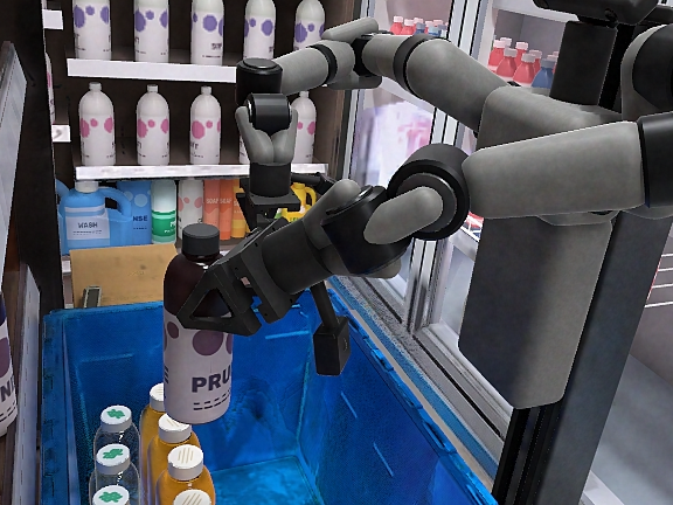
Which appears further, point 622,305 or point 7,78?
point 622,305

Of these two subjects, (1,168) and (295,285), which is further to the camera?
(295,285)

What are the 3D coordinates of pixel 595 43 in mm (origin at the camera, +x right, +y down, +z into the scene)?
(299, -241, 750)

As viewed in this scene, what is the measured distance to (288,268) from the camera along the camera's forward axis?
0.55 m

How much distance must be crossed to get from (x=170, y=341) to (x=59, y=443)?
18.4 cm

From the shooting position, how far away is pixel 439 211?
0.47m

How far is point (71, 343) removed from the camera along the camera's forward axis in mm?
921

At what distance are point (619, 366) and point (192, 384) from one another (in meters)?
0.67

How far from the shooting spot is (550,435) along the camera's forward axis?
1.01 m

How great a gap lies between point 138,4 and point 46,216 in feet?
4.40

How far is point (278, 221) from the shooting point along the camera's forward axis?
2.000 feet

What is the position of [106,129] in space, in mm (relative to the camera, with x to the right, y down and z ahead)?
(-743, -399, 2169)

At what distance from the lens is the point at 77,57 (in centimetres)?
207.5

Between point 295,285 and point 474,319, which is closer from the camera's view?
point 295,285

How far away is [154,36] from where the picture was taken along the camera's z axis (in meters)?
2.10

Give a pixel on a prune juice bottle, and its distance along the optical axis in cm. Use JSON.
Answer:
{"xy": [188, 364], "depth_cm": 61.2}

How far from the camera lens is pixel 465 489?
0.67 metres

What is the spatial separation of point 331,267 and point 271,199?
364 millimetres
